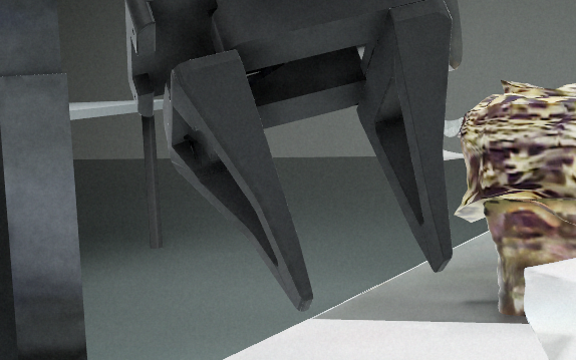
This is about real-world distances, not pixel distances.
Operator: How long would a straight line from the spot at pixel 536,298 to the spot at pixel 408,35 be?
Robot: As the crow flies, the spot at pixel 536,298 to the spot at pixel 408,35 is 9.1 cm.
Operator: Give me the range from the camera to the spot at pixel 265,16.
Robot: The spot at pixel 265,16 has a depth from the camera of 36.6 cm.
Operator: Given the spot at pixel 1,264 and the spot at pixel 536,298, return the one closer to the camera.
Robot: Out of the spot at pixel 1,264 and the spot at pixel 536,298, closest to the camera is the spot at pixel 536,298.
Operator: Report the depth value at the spot at pixel 302,104.
Robot: The camera depth at the spot at pixel 302,104 is 41.7 cm.
Operator: Which is more close to camera, the spot at pixel 408,35 or the spot at pixel 488,204?
Robot: The nearer to the camera, of the spot at pixel 408,35 and the spot at pixel 488,204, is the spot at pixel 408,35.
